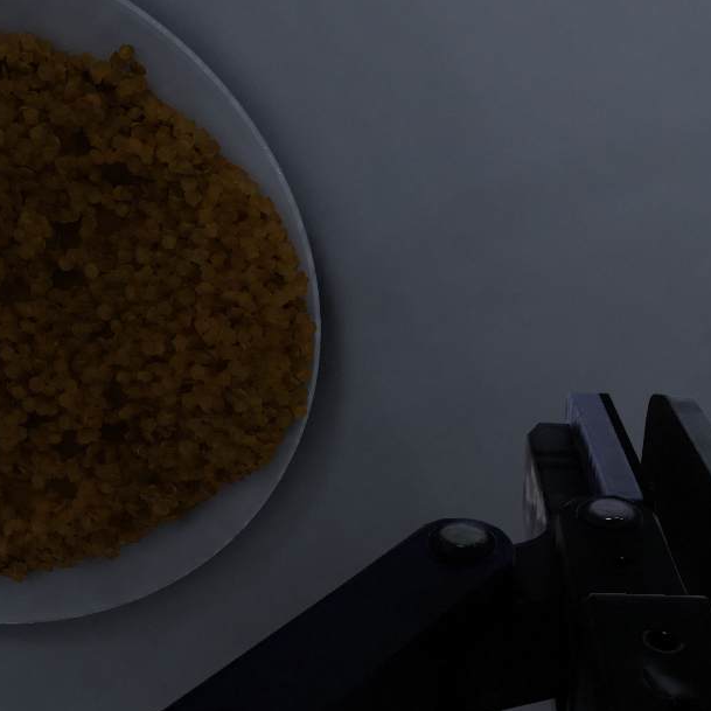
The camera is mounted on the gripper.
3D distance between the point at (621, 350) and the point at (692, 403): 0.127 meters
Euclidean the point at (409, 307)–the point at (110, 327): 0.080 meters
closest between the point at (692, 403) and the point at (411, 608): The point at (411, 608)
